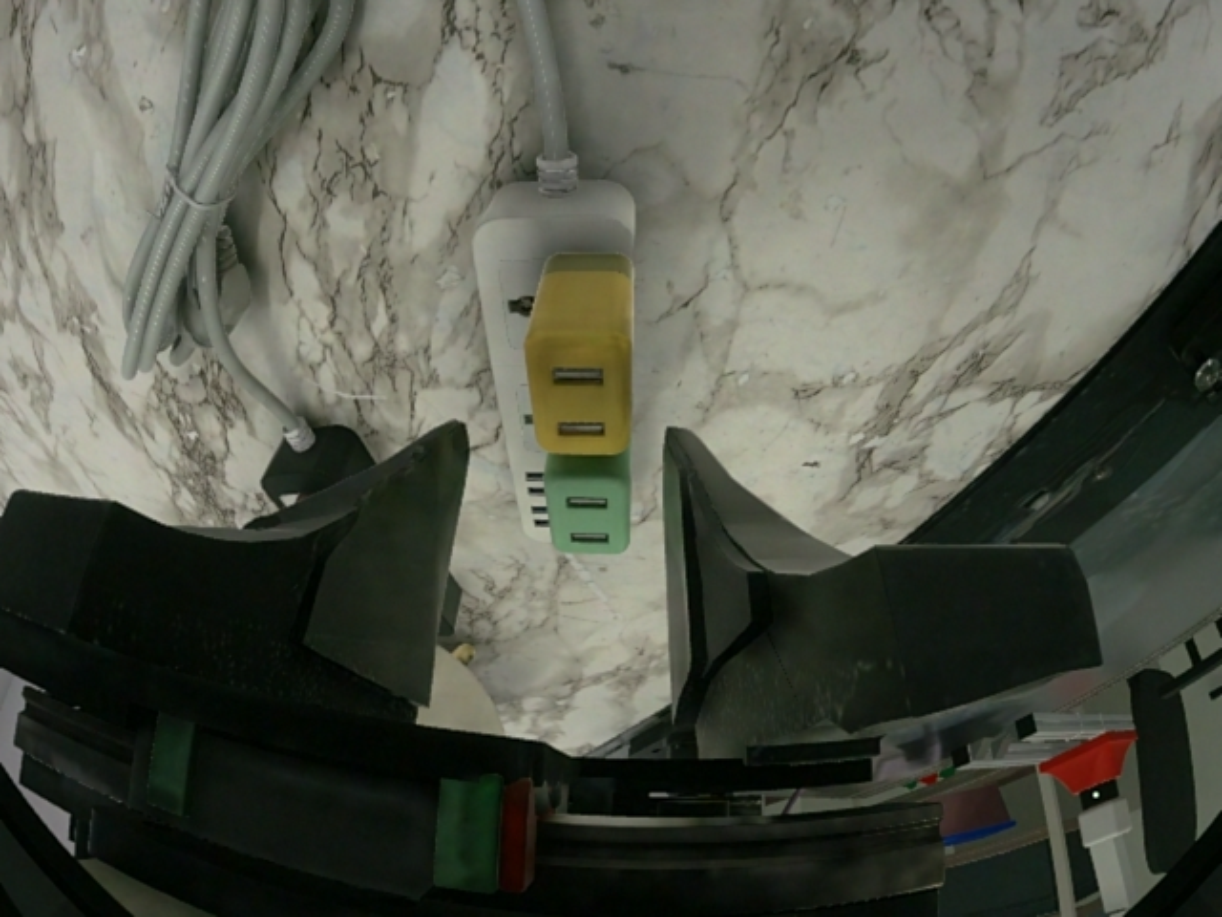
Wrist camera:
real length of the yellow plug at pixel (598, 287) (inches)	2.3
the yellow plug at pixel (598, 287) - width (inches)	1.0
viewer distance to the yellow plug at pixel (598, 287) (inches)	6.0
